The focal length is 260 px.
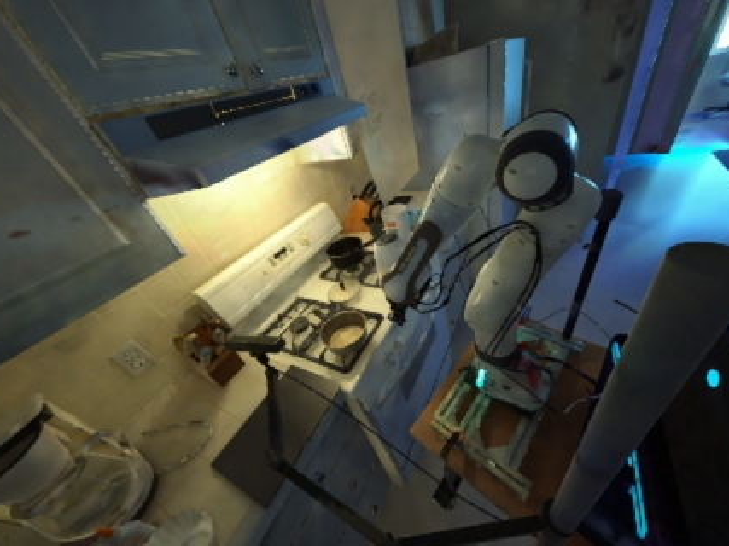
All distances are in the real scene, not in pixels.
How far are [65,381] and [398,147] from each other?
62.24 inches

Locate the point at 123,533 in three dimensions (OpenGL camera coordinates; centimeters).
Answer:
(-47.0, -51.7, -57.2)

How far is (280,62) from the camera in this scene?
84.7 cm

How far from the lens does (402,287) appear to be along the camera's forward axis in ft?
2.094

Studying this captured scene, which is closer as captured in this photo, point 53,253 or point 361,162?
point 53,253

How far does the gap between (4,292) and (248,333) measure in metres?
0.666

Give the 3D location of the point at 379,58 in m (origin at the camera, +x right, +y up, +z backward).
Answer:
(0.087, 1.022, -1.253)

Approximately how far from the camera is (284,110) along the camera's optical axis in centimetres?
85.7

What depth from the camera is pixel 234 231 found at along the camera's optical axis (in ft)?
3.694

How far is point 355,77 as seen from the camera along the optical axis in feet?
3.690

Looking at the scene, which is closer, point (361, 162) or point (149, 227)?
point (149, 227)

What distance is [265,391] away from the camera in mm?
873

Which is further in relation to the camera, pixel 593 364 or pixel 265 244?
pixel 265 244

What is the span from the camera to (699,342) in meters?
0.131

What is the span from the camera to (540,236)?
1.449ft

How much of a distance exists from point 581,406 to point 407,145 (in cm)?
147.9

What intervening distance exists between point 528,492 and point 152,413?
3.676 feet

